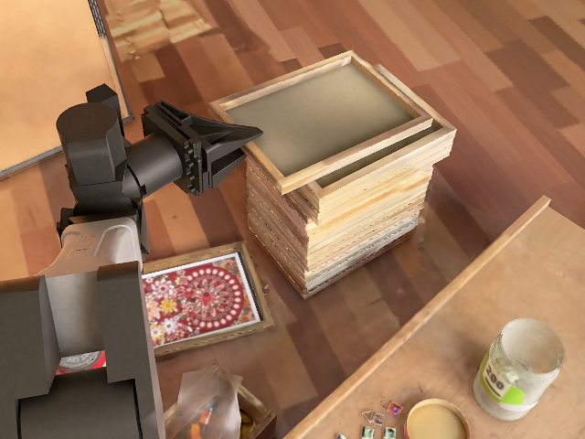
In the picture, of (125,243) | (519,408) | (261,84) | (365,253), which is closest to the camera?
(125,243)

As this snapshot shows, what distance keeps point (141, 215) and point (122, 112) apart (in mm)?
640

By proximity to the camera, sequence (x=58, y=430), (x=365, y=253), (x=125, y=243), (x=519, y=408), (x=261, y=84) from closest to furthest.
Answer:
(x=58, y=430) < (x=125, y=243) < (x=519, y=408) < (x=261, y=84) < (x=365, y=253)

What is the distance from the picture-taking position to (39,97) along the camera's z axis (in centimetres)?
112.4

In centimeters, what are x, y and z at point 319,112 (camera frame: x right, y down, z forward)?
(3.3, -13.2, 80.3)

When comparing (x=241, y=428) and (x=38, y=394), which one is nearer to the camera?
(x=38, y=394)

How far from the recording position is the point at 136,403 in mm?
409

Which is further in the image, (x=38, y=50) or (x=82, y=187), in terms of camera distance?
(x=38, y=50)

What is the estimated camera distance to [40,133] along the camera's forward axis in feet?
3.797

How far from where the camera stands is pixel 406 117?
31.78 inches

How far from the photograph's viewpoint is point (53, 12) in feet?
3.505

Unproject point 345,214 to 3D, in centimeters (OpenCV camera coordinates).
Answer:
(7.3, -0.7, 89.0)

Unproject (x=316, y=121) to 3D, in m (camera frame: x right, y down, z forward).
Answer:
(0.029, -0.119, 0.791)

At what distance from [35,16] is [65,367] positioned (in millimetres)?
569

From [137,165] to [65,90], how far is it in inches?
21.48

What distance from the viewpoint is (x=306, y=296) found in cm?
101.5

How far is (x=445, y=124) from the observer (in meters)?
0.858

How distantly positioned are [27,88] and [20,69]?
36 mm

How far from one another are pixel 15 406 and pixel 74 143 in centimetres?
28.3

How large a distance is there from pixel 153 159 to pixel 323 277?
0.387m

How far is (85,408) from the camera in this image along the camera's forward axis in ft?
1.284

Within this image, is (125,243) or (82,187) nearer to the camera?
(125,243)

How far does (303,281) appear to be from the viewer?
97.8cm
